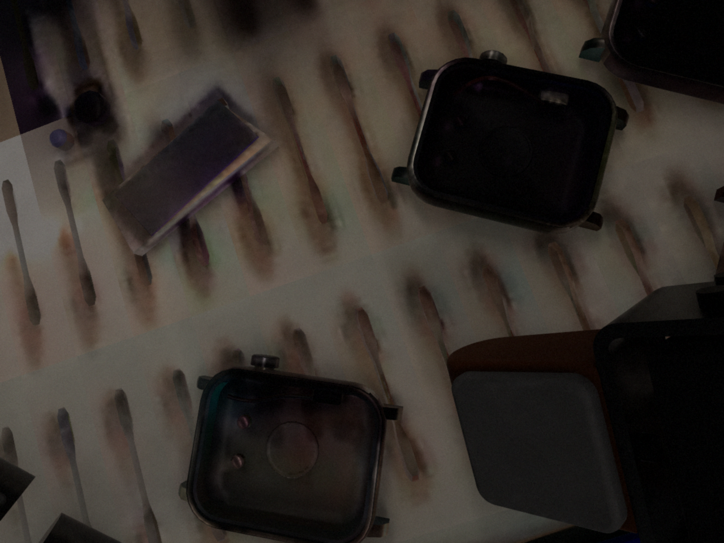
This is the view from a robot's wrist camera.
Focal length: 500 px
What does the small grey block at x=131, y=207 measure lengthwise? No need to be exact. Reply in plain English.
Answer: Roughly 4 cm at its longest.
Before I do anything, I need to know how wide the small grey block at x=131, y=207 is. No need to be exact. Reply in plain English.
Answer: That'd be about 2 cm.
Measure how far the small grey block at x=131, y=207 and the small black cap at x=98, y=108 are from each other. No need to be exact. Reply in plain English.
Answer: ~3 cm
